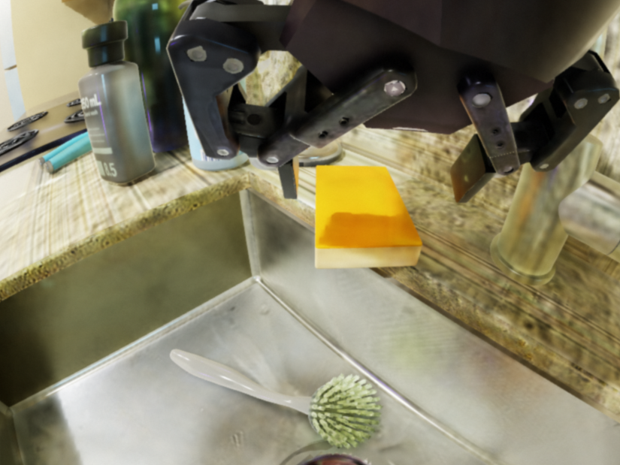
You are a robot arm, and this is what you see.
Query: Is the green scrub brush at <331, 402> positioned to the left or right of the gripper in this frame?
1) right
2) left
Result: 2
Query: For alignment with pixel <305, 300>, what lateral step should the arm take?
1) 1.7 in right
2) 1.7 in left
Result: 2
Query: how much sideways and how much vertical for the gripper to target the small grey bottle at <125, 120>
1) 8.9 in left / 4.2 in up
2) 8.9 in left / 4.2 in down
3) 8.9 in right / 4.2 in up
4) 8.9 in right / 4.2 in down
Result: 1
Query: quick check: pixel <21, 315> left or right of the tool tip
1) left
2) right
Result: 1
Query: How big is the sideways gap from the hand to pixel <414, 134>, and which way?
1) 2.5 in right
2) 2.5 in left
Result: 1
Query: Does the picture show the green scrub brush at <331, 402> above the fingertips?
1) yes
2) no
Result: 2
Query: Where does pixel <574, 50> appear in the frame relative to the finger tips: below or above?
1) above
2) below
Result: 1
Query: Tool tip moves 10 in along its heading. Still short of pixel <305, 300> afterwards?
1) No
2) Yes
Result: 1
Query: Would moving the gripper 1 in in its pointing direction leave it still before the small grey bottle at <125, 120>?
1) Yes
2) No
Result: 1
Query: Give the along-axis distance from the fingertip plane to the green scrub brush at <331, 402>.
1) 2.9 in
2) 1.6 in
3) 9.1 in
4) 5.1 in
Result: 4
